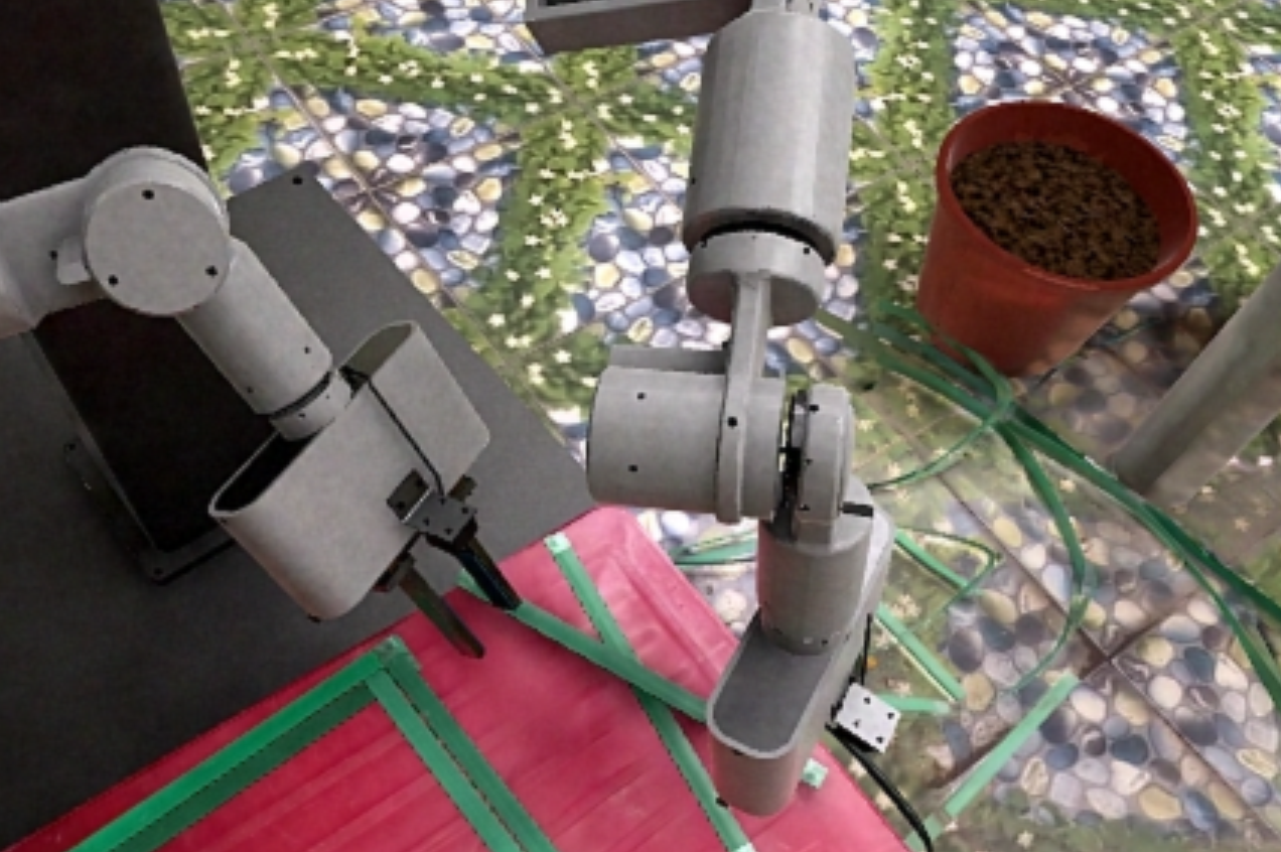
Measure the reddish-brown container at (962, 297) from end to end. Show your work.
Real size ≈ 35.3 cm
Endpoints: (1040, 374), (1080, 105)
Size in pixels = sqrt((1080 - 1040)^2 + (374 - 105)^2) = 272 px
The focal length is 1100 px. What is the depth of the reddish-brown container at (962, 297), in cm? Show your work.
Distance = focal length * real size / size in pixels = 1100 * 35.3 / 272 = 142.8 cm
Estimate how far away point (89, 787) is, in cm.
85.6
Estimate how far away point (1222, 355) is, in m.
1.228
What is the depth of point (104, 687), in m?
0.897
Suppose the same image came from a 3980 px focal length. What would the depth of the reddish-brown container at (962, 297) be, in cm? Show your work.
Distance = focal length * real size / size in pixels = 3980 * 35.3 / 272 = 516.5 cm
